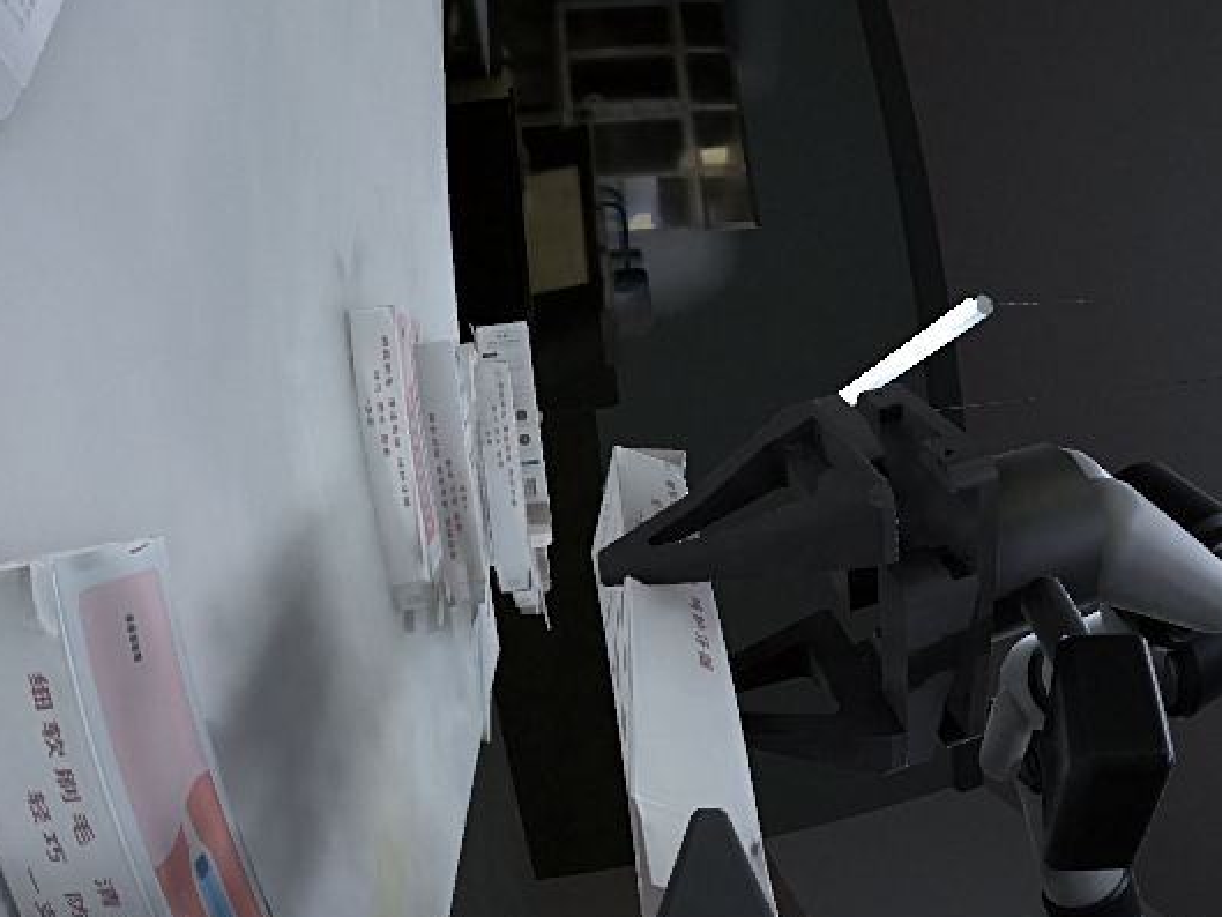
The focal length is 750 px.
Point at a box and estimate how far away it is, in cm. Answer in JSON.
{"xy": [493, 440], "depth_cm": 59.3}
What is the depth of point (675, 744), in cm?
14.3
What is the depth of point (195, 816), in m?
0.117
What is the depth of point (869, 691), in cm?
22.3
